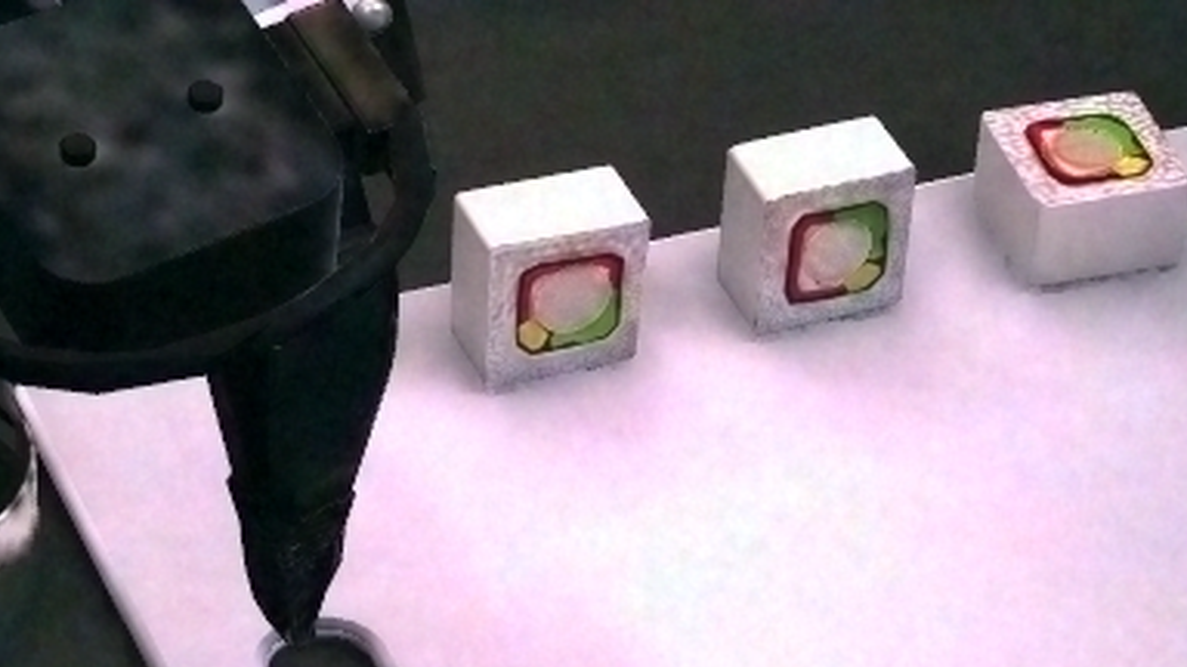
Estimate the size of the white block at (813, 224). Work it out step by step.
True size ≈ 4.3 cm
Opposite edges: (720, 245), (911, 204)
Size in pixels = √((911 − 720)² + (245 − 204)²) = 195 px
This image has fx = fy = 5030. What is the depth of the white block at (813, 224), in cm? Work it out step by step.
Depth = focal length × true size / size in pixels = 5030 × 4.3 / 195 = 110.9 cm
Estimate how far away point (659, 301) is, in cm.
110.5
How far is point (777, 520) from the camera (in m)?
1.05
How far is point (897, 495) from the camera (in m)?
1.06
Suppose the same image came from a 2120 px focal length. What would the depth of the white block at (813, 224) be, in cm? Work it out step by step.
Depth = focal length × true size / size in pixels = 2120 × 4.3 / 195 = 46.7 cm
